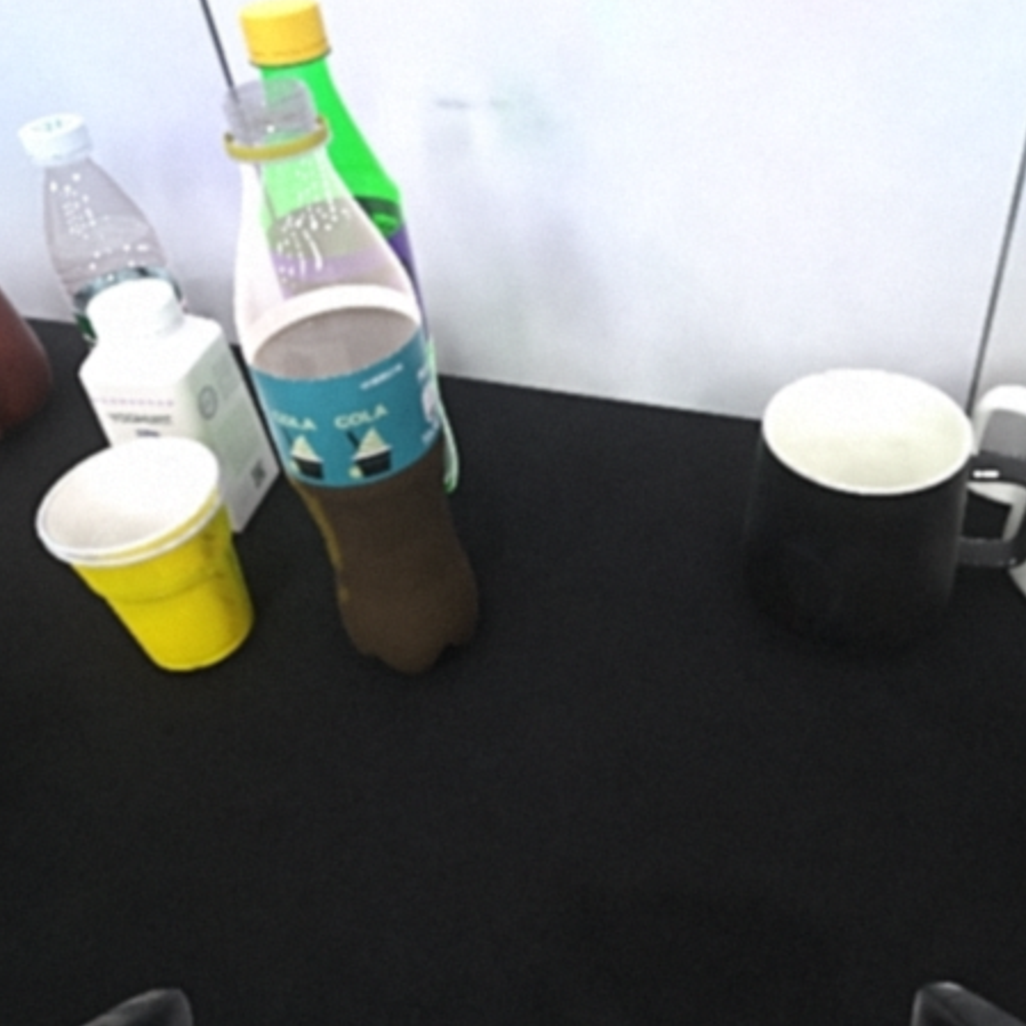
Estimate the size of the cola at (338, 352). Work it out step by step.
Actual size: about 22.7 cm
Edge pixels: (248, 82), (438, 653)
Size in the image = sqrt((438 - 248)^2 + (653 - 82)^2) = 602 px
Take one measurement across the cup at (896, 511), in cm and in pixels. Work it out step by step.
Actual size: about 11.8 cm
Edge pixels: (873, 651), (918, 379)
Size in the image = sqrt((918 - 873)^2 + (651 - 379)^2) = 276 px
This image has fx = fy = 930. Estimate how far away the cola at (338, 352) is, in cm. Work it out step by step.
Depth = focal length * actual size / size in the image = 930 * 22.7 / 602 = 35.1 cm
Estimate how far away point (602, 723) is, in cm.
38.9
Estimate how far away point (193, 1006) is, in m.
0.317
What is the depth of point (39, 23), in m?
0.530
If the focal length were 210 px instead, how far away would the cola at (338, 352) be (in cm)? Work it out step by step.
Depth = focal length * actual size / size in the image = 210 * 22.7 / 602 = 7.9 cm
